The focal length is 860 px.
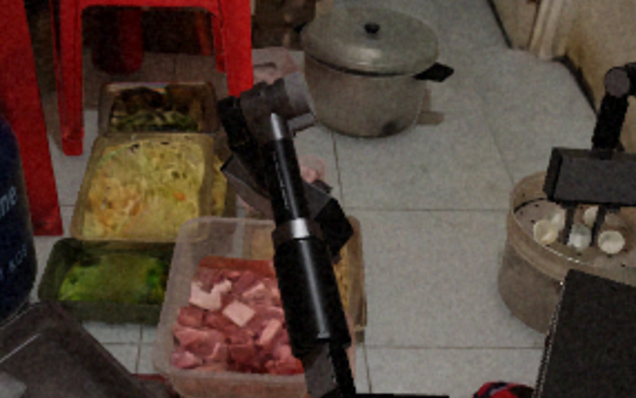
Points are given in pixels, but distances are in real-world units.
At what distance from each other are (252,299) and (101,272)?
12.57 inches

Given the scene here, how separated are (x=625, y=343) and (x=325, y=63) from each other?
107.0 centimetres

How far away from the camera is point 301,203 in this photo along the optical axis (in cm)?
80.5

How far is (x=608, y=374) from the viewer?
1.044 m

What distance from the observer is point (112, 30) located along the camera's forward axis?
2.148 metres

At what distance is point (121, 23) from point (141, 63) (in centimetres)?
14.4

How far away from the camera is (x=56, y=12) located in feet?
5.659

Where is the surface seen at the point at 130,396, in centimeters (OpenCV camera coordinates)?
(-28.5, 29.9, 129.1)

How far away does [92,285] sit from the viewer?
1.552 metres

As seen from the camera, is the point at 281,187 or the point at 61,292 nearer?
the point at 281,187

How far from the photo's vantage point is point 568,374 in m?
1.039

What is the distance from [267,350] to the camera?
136.3 cm

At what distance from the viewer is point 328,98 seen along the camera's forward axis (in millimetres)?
2038

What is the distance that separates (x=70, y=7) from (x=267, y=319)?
2.591ft

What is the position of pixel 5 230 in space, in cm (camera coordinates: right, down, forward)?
(-49.8, 5.0, 134.4)

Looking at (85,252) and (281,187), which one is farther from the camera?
(85,252)
